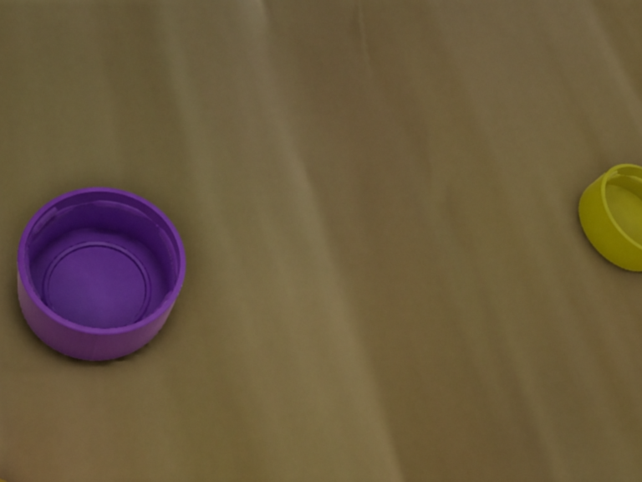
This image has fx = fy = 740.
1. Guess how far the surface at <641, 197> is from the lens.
About 22.5 centimetres
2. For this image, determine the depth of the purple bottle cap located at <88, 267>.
About 15.6 centimetres
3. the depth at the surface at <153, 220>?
About 15.3 centimetres
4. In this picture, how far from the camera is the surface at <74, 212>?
About 15.2 centimetres
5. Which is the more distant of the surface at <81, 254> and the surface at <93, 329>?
The surface at <81, 254>
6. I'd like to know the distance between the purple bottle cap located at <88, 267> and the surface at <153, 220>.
About 1.8 centimetres
